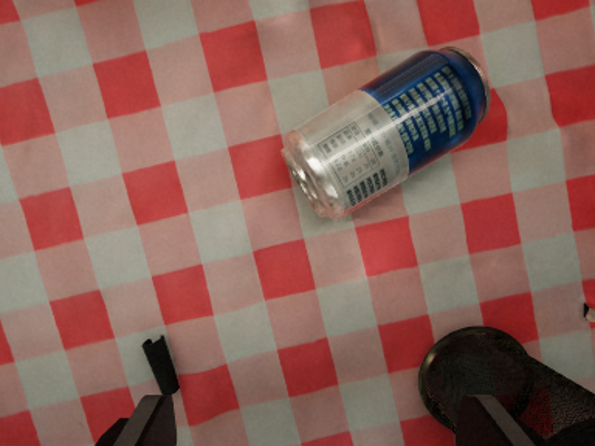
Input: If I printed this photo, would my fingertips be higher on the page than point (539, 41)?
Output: No.
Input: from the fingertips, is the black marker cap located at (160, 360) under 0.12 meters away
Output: No.
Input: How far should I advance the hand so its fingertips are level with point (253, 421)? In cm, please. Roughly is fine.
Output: 11
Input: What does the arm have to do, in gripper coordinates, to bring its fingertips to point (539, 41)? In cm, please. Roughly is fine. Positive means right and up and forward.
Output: [+18, +16, +16]
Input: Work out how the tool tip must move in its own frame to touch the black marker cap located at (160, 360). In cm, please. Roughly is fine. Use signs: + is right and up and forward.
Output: [-11, -7, +11]
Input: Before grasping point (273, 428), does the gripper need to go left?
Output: Yes.
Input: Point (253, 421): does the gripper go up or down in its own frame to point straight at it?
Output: down
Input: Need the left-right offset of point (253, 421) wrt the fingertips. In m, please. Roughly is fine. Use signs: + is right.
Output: -0.04
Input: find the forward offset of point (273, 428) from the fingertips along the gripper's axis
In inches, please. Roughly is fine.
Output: 4
